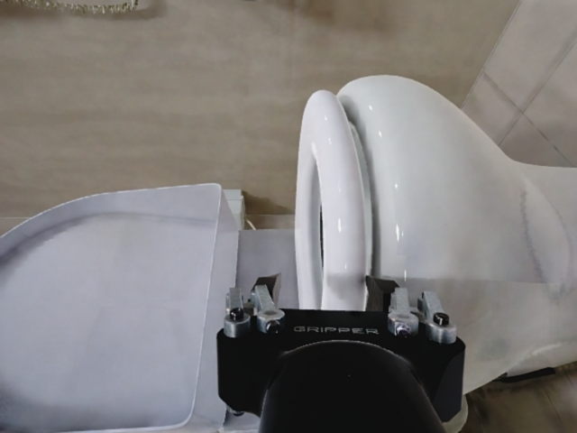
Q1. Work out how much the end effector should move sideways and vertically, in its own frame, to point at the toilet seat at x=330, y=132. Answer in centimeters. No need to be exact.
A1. 1 cm to the right, 12 cm up

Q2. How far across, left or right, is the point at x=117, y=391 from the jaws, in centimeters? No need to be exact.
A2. 30 cm to the left

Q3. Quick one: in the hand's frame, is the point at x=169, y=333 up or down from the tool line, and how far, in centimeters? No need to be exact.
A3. 19 cm down

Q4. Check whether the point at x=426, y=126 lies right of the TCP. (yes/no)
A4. Yes

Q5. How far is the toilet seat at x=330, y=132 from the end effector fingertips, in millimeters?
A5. 120 mm

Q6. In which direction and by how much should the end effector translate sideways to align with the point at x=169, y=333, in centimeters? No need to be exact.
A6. 26 cm to the left

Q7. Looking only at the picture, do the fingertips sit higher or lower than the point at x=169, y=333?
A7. Higher

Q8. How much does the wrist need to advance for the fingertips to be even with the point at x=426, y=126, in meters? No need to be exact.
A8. 0.02 m

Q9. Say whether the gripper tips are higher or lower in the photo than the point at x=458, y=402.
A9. Higher

